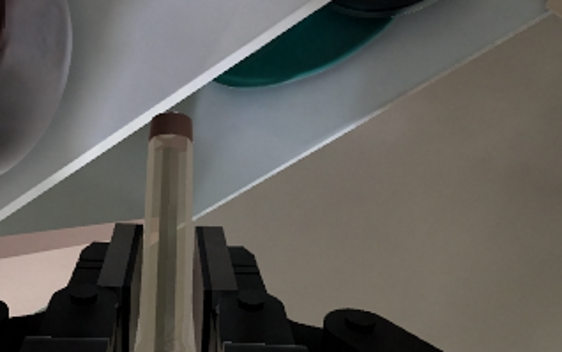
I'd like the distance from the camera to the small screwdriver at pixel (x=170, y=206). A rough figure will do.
Around 0.16 metres.
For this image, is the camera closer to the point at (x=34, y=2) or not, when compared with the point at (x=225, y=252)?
No.
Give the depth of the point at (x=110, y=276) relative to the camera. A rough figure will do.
Around 0.12 metres.
